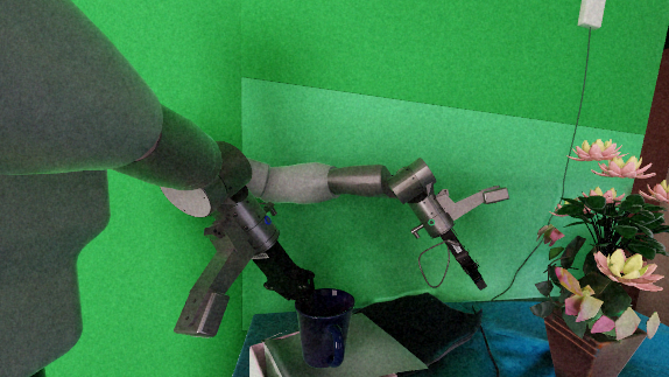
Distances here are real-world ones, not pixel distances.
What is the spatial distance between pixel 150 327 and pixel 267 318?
0.295 m

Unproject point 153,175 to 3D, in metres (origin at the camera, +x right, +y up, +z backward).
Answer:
(-0.131, 0.007, -0.231)

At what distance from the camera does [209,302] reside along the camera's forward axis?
0.315 m

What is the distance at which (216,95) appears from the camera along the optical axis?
729mm

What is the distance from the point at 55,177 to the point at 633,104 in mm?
1519

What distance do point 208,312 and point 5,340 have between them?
0.235 meters

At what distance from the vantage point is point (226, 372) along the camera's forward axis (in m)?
0.783

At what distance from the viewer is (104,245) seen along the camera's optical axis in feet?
2.414

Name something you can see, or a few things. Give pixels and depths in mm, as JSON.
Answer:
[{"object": "dark mug", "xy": [333, 306], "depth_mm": 480}, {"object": "flower planter", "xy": [579, 333], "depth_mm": 389}]

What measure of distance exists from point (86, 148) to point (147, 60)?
26.65 inches

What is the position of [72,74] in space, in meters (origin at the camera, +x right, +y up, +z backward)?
(-0.105, 0.046, -0.137)

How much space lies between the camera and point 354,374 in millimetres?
418

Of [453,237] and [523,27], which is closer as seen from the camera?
[453,237]

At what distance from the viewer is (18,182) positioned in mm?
351

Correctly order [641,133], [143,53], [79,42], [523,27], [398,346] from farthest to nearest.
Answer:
[641,133] > [523,27] > [143,53] > [398,346] > [79,42]

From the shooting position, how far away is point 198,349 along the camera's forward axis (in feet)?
2.533

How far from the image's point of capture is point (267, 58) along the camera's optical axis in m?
0.732

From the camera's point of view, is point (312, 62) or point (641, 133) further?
point (641, 133)
